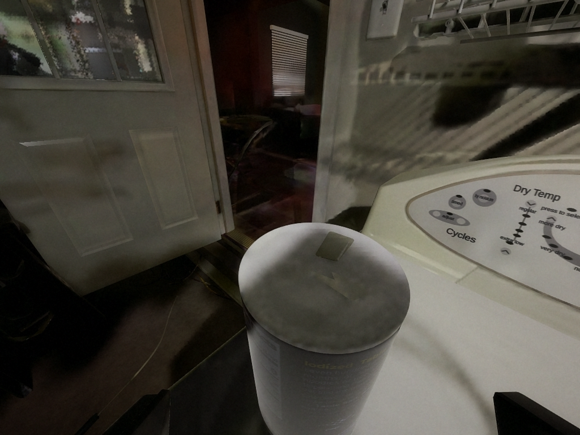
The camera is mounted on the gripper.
1. Depth reading at the white canister at (319, 362)?
[a] 82 millimeters [b] 40 millimeters
a
2. the depth at point (109, 29)?
[a] 427 millimeters [b] 830 millimeters [c] 220 millimeters
b
3. Does point (437, 66) fall at a range of less than 1000 millimeters from the camera?
[a] No [b] Yes
b
4. distance from camera to point (420, 124)?
[a] 534 millimeters [b] 1158 millimeters
a
